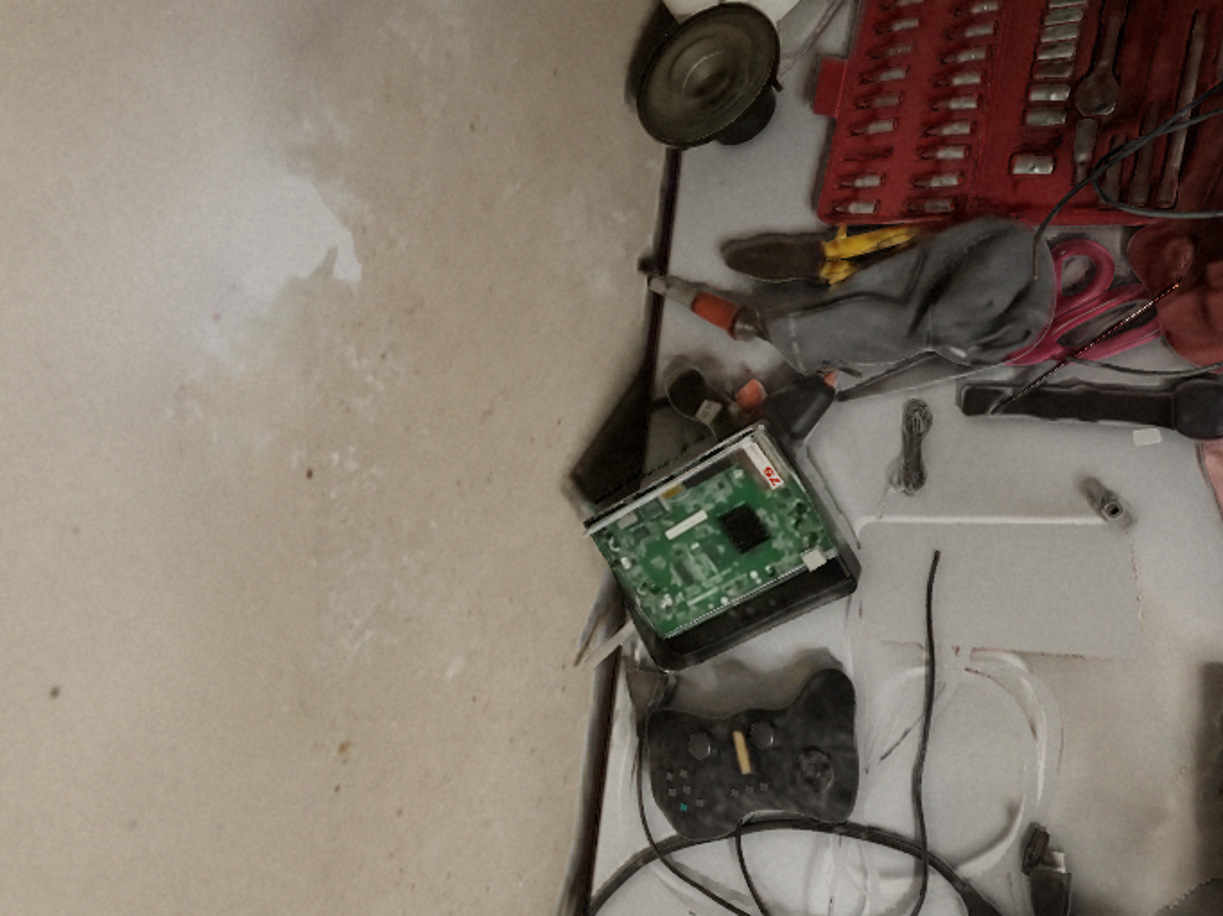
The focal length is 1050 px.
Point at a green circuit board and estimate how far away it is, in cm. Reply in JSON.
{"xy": [734, 504], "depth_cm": 76.9}
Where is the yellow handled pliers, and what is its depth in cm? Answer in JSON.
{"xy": [779, 260], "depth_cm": 86.1}
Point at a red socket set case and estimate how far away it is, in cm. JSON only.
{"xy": [958, 8], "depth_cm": 83.4}
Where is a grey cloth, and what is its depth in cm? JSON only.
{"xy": [917, 293], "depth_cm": 75.0}
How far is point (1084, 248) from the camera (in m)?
0.709
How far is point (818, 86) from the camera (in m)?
0.891
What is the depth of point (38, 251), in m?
0.568
